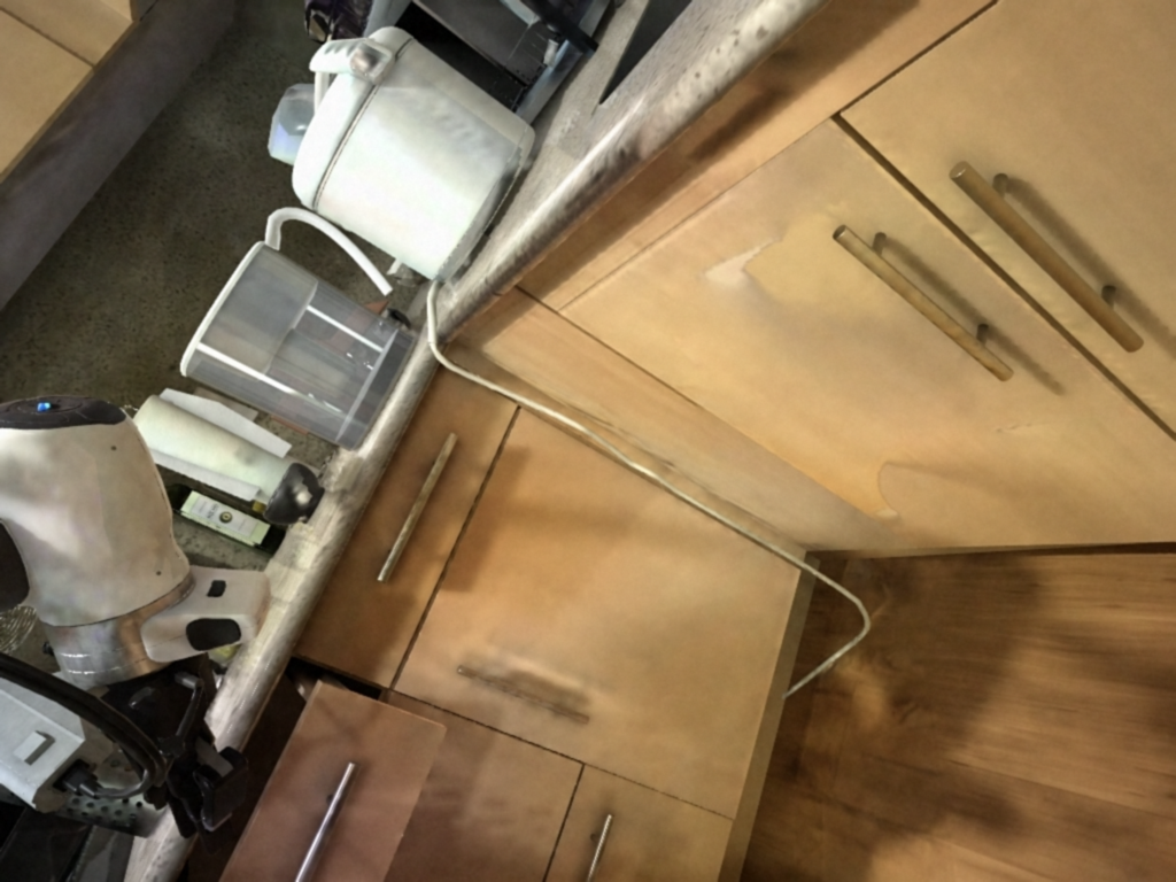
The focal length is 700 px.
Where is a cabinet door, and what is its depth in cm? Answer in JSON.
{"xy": [685, 634], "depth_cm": 107.8}
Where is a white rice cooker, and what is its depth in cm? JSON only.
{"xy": [405, 134], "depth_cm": 83.6}
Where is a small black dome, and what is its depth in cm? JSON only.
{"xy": [294, 484], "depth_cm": 104.4}
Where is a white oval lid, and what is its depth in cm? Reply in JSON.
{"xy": [215, 306], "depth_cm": 88.9}
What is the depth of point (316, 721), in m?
0.605
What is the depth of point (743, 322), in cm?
68.3
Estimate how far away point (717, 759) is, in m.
1.071
